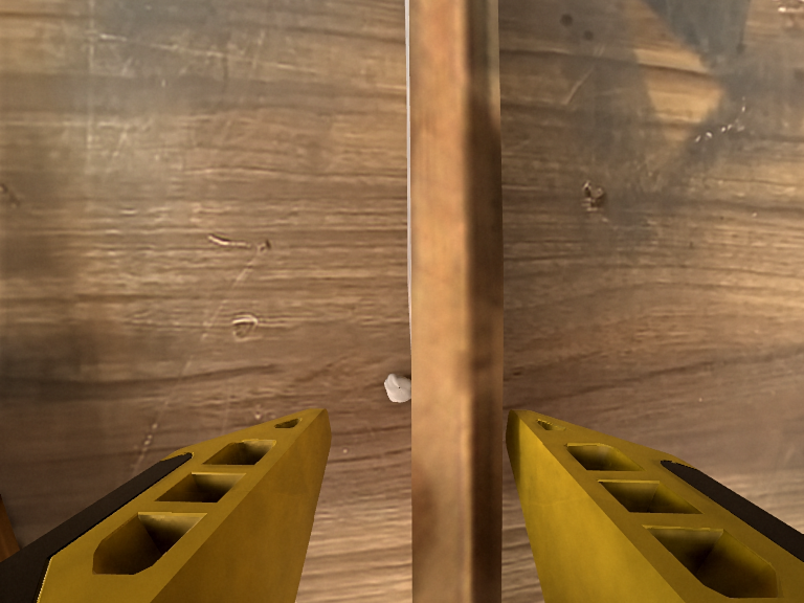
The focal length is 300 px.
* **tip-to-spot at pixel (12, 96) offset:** 21 centimeters left; 11 centimeters up; 10 centimeters forward
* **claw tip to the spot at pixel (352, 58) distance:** 20 centimeters
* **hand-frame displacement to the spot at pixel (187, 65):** 13 centimeters left; 12 centimeters up; 12 centimeters forward
